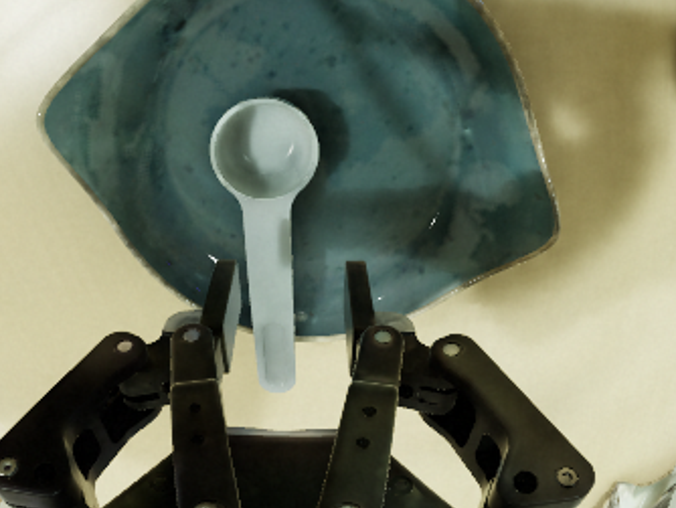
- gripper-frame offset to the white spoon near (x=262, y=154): Left 1 cm, then up 3 cm, then forward 5 cm.
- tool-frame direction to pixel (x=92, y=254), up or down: Down.
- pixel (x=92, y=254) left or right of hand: Left.
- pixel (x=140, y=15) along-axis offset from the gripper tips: 3 cm.
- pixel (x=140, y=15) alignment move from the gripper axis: Left 6 cm, then up 9 cm.
